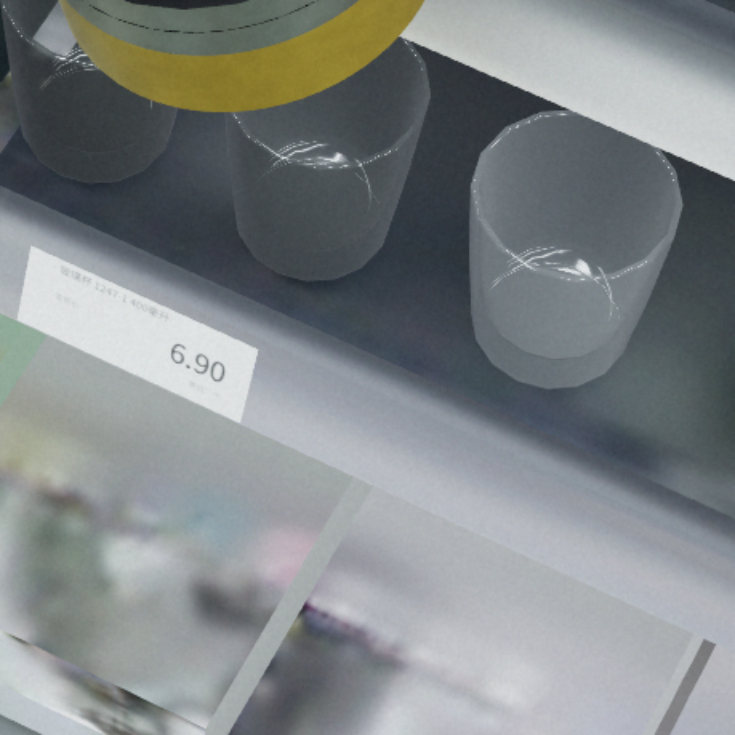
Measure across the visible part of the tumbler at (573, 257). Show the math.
True size ≈ 7.0 cm
Opposite edges: (469, 214), (651, 289)
Size in the image = sqrt((651 - 469)^2 + (289 - 214)^2) = 197 px
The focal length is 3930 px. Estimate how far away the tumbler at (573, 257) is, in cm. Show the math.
Depth = focal length * true size / size in the image = 3930 * 7.0 / 197 = 139.6 cm
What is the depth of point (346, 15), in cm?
60.0
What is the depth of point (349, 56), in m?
0.608
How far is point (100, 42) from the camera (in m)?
0.612
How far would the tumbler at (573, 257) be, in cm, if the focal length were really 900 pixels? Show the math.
Depth = focal length * true size / size in the image = 900 * 7.0 / 197 = 32.0 cm
